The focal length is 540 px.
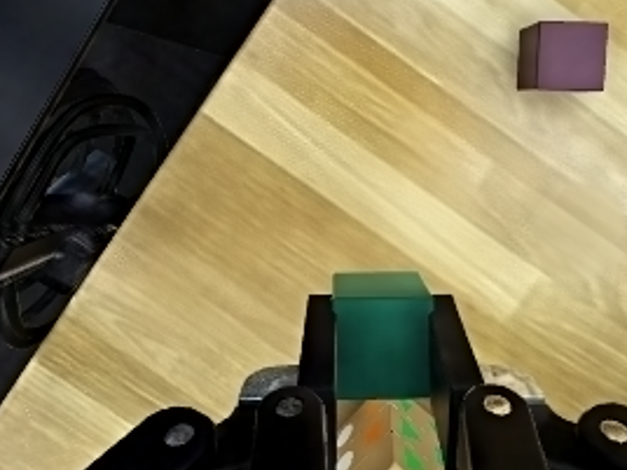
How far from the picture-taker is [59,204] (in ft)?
0.82

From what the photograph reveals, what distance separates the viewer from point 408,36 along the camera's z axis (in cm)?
20.9

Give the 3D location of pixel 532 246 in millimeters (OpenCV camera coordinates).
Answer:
(95, 2, 227)

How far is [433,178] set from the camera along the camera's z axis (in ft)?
0.73

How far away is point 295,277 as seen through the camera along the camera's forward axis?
24.1 centimetres

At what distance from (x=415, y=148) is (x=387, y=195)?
0.02 m

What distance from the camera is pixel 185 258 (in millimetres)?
243

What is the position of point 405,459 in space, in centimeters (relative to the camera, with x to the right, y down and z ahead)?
(3.4, 7.5, 20.3)

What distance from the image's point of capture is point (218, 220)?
0.24 metres

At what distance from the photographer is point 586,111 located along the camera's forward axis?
0.689 ft

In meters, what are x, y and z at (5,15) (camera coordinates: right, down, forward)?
(-0.105, -0.078, 0.183)

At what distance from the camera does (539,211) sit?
223 mm

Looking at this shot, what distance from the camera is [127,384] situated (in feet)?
0.85
